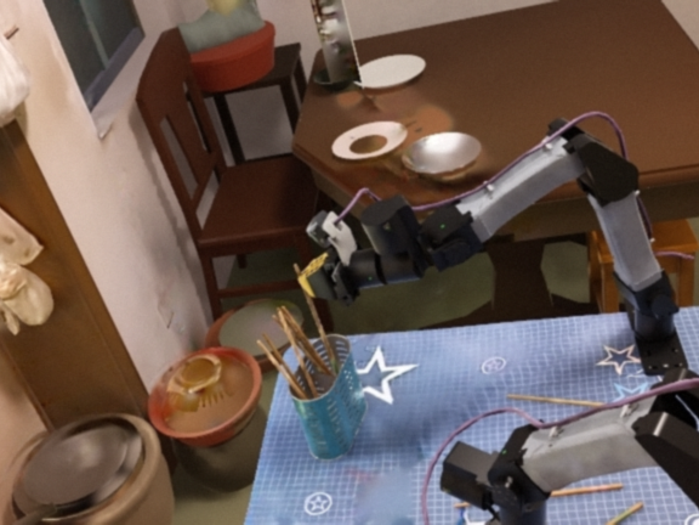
Q1. Camera-to-pixel [489, 215] range? Round it.
A1. About 116 centimeters

Q2. Estimate how far from the lens the shiny silver plate at pixel [437, 150] is. Round it.
A2. About 208 centimeters

Q3. Tell me the distance from the viewpoint to pixel [439, 215]. Round it.
A3. About 119 centimeters

Q4. checking depth order, pixel [620, 412] or pixel [342, 371] nearer the camera?
A4. Pixel [620, 412]

Q5. Out of pixel [447, 235] and pixel [638, 332], which one is the farther away?
A5. Pixel [638, 332]

Q6. Is pixel [469, 250] more distant from the camera than 190 centimeters? Write 1 for yes and 0 for no.
A6. 0

Q7. Estimate the distance that separates pixel [469, 250] and the shiny silver plate at pixel [437, 150]. Round it.
A7. About 96 centimeters

